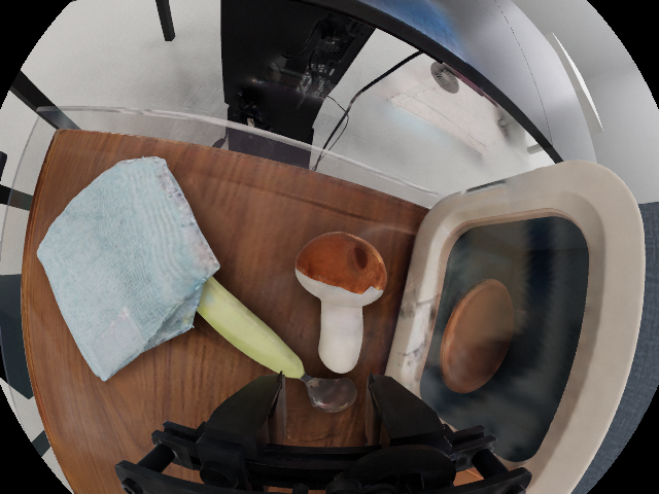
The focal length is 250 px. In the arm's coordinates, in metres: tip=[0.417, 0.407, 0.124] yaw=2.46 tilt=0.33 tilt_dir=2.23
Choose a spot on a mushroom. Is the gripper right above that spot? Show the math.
Mushroom: at (341, 272)
Spot straight below the gripper: (296, 351)
Error right in the image ≈ 0.011 m
Error up in the image ≈ 0.054 m
Image right, in the arm's axes = (cos(yaw), sin(yaw)) = (cos(2.46), sin(2.46)) = (-0.777, 0.630)
Image up, in the arm's axes = (-sin(yaw), cos(yaw)) = (-0.630, -0.777)
Move = error right × image right + error up × image up = 0.011 × (-0.777, 0.630) + 0.054 × (-0.630, -0.777) = (-0.043, -0.035) m
New position = tip + move = (0.417, 0.407) + (-0.043, -0.035) = (0.374, 0.372) m
Distance to move = √((-0.043)² + (-0.035)²) = 0.055 m
Lined up (within 0.02 m)? 0.055 ≥ 0.02, so no
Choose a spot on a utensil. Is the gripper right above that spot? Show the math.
Utensil: at (243, 321)
Spot straight below the gripper: (296, 351)
Error right in the image ≈ -0.032 m
Error up in the image ≈ 0.025 m
Image right, in the arm's axes = (cos(yaw), sin(yaw)) = (cos(2.46), sin(2.46)) = (-0.777, 0.630)
Image up, in the arm's axes = (-sin(yaw), cos(yaw)) = (-0.630, -0.777)
Move = error right × image right + error up × image up = -0.032 × (-0.777, 0.630) + 0.025 × (-0.630, -0.777) = (0.009, -0.040) m
New position = tip + move = (0.417, 0.407) + (0.009, -0.040) = (0.426, 0.367) m
Distance to move = √(0.009² + (-0.040)²) = 0.041 m
Lined up (within 0.02 m)? 0.041 ≥ 0.02, so no
